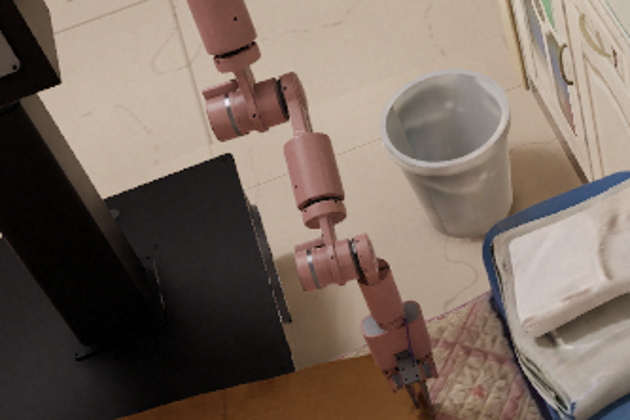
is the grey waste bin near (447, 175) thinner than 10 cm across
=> no
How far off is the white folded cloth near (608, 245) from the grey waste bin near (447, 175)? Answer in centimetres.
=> ~78 cm
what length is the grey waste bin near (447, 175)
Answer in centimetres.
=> ~35 cm
